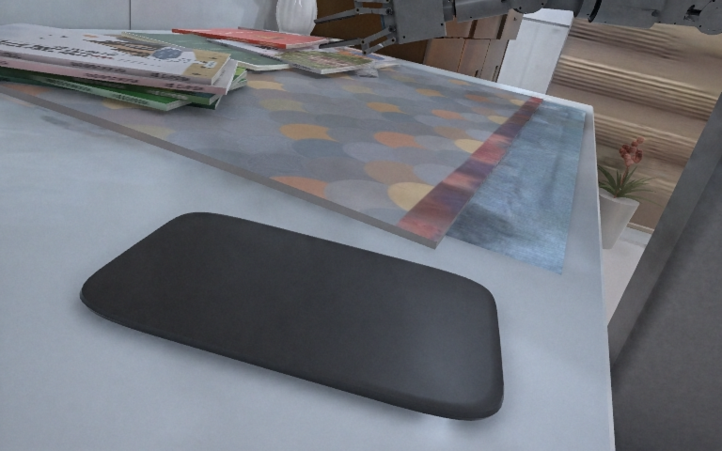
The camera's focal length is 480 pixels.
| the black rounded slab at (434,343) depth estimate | 0.192 metres |
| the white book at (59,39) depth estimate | 0.475 metres |
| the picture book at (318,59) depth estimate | 0.765 metres |
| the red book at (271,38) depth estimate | 0.833 metres |
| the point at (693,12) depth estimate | 0.799 metres |
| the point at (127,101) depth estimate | 0.404 metres |
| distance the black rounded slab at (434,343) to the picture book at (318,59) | 0.658 metres |
